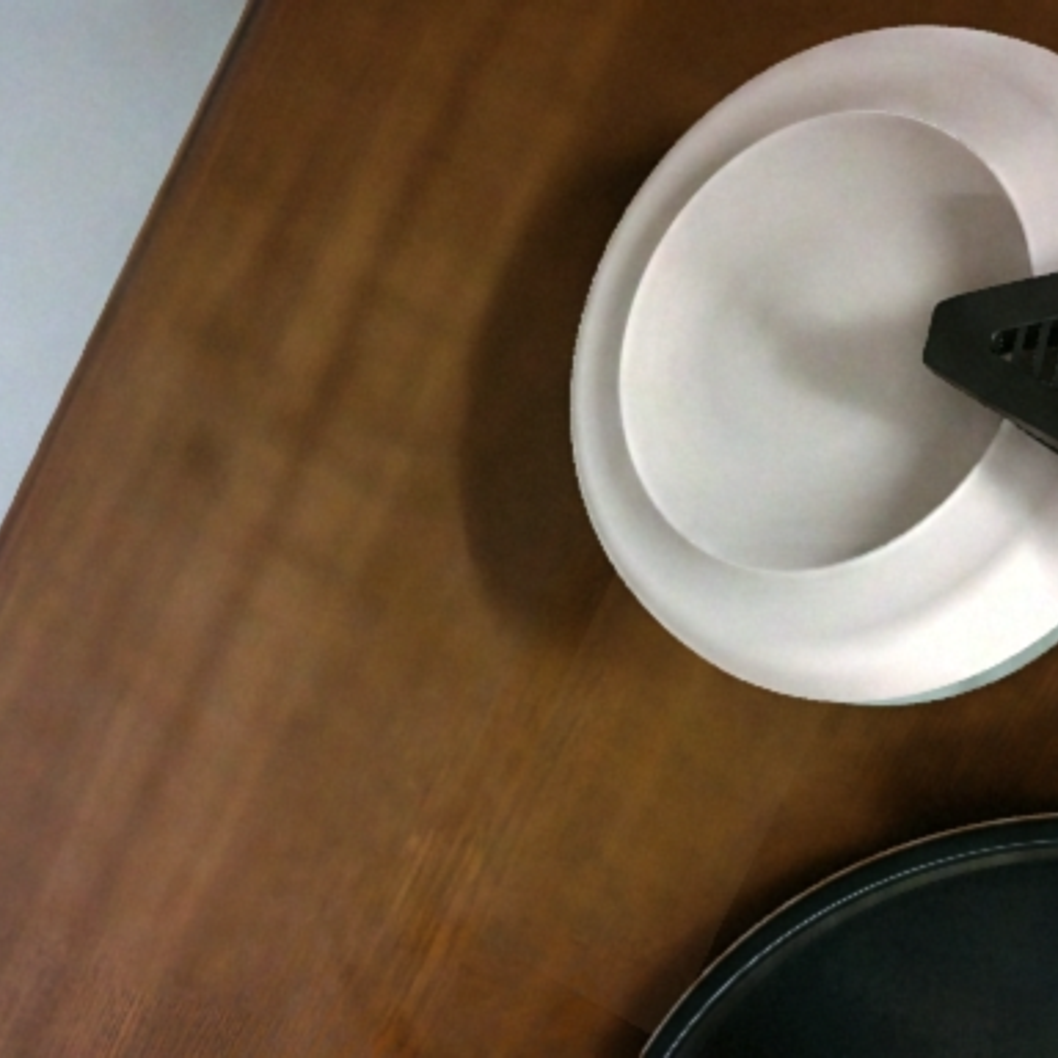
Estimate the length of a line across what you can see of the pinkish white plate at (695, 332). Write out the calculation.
Actual span: about 17.0 cm
Edges: (820, 699), (930, 25)
Span in the image = sqrt((930 - 820)^2 + (699 - 25)^2) = 683 px
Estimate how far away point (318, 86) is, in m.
0.393
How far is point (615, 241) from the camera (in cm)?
30.5
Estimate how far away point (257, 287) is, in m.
0.394
